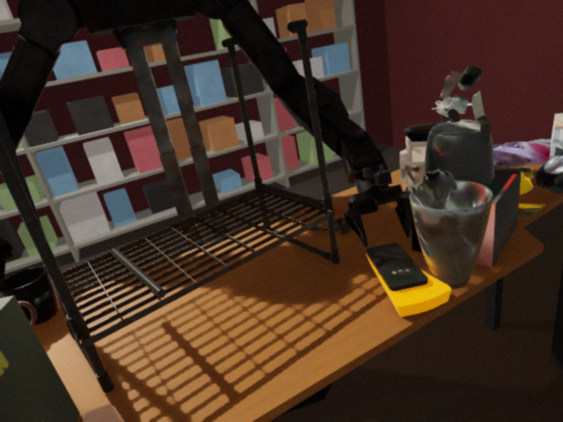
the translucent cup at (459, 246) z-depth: 24.3 inches
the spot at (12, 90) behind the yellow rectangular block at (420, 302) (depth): 12.2 inches
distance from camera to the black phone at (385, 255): 29.7 inches
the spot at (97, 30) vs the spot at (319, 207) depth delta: 4.9 inches
